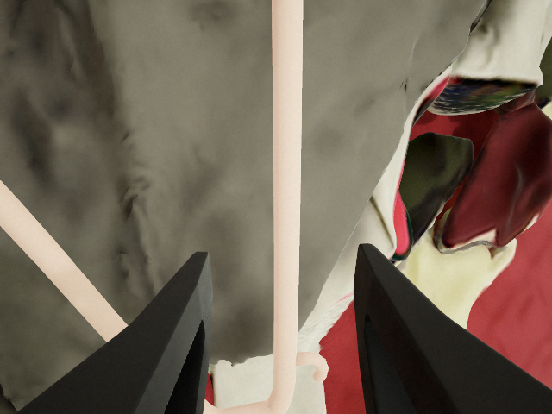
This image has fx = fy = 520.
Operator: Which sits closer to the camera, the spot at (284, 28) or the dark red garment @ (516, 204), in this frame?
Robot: The spot at (284, 28), it seems.
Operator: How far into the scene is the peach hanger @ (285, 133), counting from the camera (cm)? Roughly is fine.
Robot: Roughly 15 centimeters from the viewpoint.
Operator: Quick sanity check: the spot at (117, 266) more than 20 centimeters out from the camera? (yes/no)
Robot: Yes
